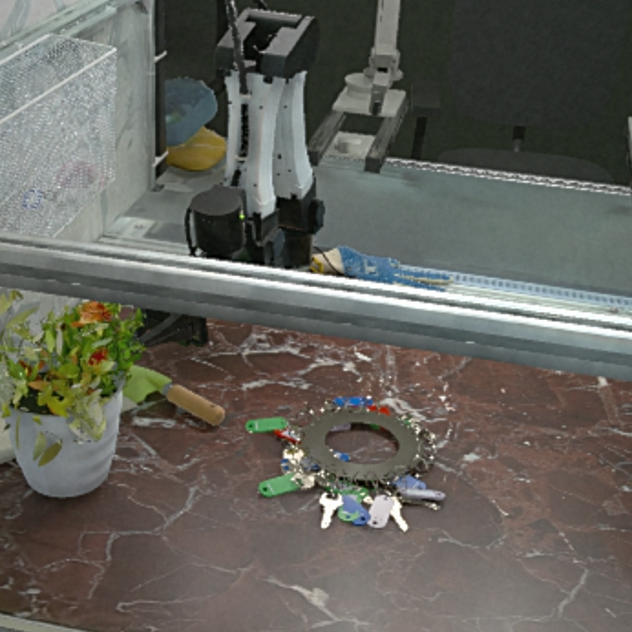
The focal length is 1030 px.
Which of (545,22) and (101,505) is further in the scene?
(545,22)

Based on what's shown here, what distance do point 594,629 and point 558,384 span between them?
430mm

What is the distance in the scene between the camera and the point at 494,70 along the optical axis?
2845mm

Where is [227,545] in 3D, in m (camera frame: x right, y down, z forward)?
(-0.089, 0.230, 1.023)

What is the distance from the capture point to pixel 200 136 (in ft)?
6.524

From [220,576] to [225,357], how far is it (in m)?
0.408

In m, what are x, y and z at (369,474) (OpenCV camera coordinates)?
(0.059, 0.173, 1.120)

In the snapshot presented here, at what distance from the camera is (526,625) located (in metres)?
0.951

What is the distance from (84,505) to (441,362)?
1.705ft

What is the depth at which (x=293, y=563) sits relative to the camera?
1006 mm

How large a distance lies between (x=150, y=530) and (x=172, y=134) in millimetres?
1046

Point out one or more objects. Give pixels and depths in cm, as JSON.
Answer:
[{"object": "large keyring", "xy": [309, 435], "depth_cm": 117.9}, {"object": "potted plant", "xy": [46, 426], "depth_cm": 100.4}, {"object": "small garden trowel", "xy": [156, 382], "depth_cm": 124.2}]

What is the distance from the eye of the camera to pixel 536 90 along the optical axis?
2.855m

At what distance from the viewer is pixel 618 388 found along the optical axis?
1.328m

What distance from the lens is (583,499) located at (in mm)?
1122

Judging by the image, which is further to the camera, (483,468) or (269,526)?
(483,468)

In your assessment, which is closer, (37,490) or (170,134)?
(37,490)

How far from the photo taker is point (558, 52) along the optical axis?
2.817 meters
